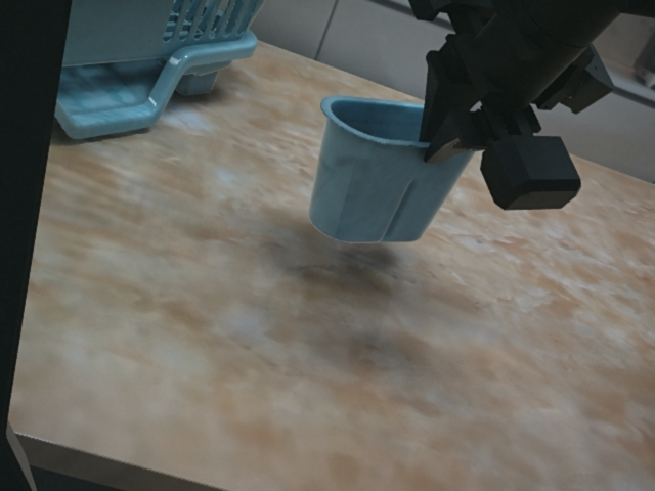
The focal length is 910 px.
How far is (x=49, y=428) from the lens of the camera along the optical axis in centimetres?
48.4

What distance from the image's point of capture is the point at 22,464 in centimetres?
26.6

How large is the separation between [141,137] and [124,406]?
1.083 feet

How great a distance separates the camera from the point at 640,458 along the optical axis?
65.7 cm

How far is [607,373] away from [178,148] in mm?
409

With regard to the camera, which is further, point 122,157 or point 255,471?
point 122,157

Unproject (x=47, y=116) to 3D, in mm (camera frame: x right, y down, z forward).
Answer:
(-74, -34, 238)

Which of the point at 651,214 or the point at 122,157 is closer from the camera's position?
the point at 122,157

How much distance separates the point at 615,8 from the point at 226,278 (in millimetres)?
318

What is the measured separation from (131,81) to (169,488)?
1.425ft

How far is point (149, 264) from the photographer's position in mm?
637

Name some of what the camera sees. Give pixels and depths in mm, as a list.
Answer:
- blue cutlery cup (359,166): 655 mm

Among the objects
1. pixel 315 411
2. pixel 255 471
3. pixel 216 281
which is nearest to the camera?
pixel 255 471

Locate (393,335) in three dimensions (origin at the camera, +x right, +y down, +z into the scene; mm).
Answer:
(49, 67, 674)

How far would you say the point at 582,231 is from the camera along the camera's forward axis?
0.965 meters

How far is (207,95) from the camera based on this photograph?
0.906 meters

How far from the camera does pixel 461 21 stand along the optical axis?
631 mm

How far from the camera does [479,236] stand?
0.864 meters
